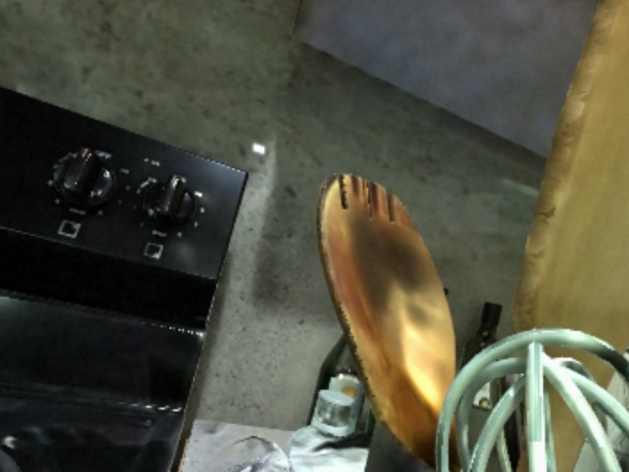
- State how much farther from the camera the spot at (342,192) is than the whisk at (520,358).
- Seen from the camera, the spot at (342,192) lies further off than the whisk at (520,358) by about 7.5 cm.
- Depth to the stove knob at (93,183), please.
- Seen from the camera, the stove knob at (93,183) lies at a depth of 36.2 cm.
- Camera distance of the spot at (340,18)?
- The z-distance from the camera to the spot at (340,18) is 51.2 cm.
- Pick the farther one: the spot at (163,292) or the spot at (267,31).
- Between the spot at (163,292) and the spot at (267,31), the greater distance from the camera belongs to the spot at (267,31).
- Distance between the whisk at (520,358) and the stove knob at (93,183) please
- Measured in 3D, the distance from the whisk at (520,358) to the stove knob at (93,183) is 39.9 cm.
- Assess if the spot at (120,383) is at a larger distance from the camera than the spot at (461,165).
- nope
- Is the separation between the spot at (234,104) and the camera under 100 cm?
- yep
